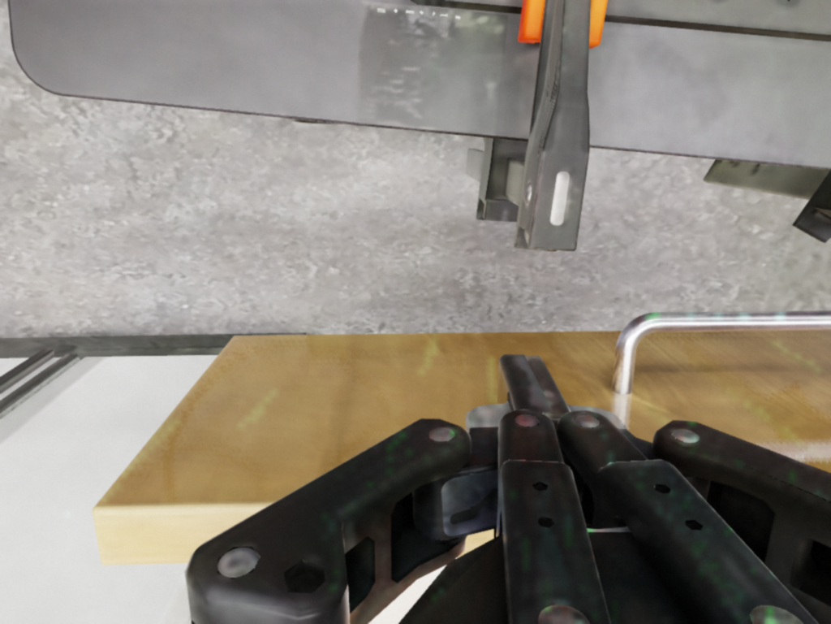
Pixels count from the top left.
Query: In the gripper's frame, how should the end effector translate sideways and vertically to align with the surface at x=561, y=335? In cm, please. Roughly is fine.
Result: 5 right, 3 down
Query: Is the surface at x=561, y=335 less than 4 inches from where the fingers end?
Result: no
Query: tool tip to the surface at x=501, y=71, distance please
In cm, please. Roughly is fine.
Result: 13
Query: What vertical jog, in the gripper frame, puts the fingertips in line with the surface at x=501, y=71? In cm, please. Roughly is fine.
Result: 9 up
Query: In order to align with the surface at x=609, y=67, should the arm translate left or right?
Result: right
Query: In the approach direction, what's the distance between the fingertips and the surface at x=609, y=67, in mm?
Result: 93
